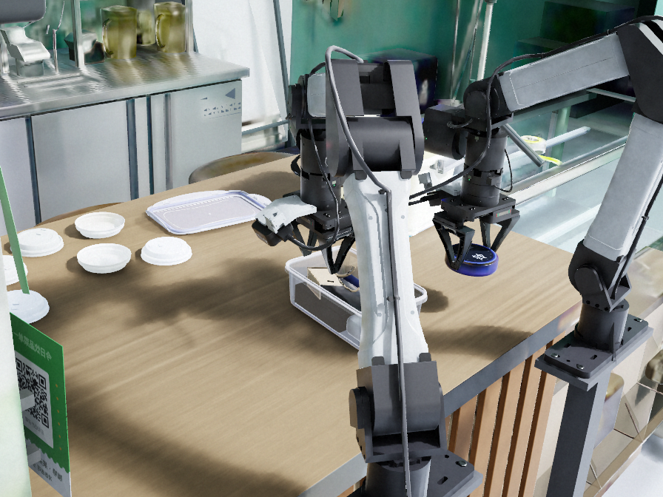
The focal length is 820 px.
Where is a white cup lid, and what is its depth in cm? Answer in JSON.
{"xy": [167, 256], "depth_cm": 132.3}
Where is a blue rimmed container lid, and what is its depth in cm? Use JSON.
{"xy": [179, 213], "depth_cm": 151.5}
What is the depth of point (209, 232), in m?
1.45
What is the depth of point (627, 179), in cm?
104.3
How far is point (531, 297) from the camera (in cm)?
132.1
